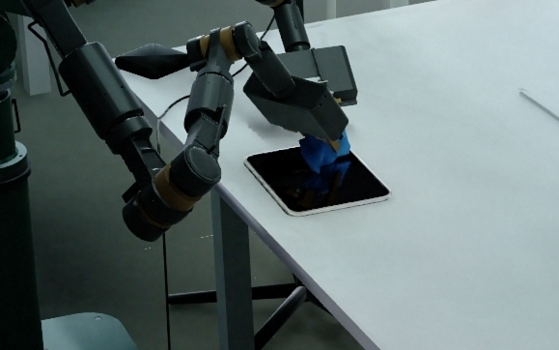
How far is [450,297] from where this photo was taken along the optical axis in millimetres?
3180

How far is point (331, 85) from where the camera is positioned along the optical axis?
12.095ft

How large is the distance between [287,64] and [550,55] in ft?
1.760

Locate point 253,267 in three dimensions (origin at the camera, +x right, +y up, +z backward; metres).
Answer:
(-0.056, -0.196, -4.957)

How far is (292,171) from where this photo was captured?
3.571 m

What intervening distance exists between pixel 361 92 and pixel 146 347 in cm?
100.0

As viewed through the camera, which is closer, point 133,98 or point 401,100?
point 133,98

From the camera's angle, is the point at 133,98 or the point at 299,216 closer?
the point at 133,98

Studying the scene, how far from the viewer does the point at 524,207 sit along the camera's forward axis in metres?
3.433

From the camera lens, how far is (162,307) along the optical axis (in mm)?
4803

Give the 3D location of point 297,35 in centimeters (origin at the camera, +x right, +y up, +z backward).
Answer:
(2.9, 22.4, -373.8)

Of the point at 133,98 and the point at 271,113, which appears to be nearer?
the point at 133,98

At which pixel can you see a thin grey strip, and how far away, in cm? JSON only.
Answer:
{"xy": [528, 99], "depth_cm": 380.0}

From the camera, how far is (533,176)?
3.533 meters

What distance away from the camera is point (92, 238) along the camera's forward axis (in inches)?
201.65

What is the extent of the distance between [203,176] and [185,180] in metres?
0.024

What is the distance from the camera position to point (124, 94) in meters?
3.207

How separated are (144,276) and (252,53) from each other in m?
1.630

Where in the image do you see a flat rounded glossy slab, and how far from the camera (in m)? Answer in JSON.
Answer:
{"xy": [348, 185], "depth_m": 3.516}
